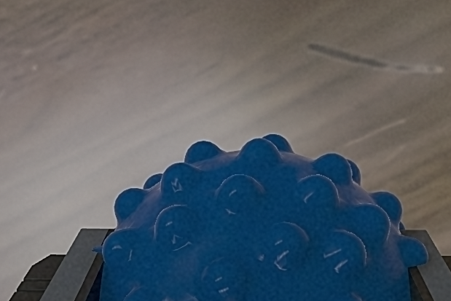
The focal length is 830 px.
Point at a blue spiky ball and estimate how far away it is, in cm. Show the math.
Pixel: (217, 296)
Edges: (99, 292), (410, 292)
Size in the image = 410 - 99 = 311 px
Physical size ≈ 4.8 cm
Depth = focal length × physical size / size in the image = 830 × 4.8 / 311 = 12.8 cm
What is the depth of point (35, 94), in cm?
23.2
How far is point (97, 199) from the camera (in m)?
0.238
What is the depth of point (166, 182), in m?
0.134
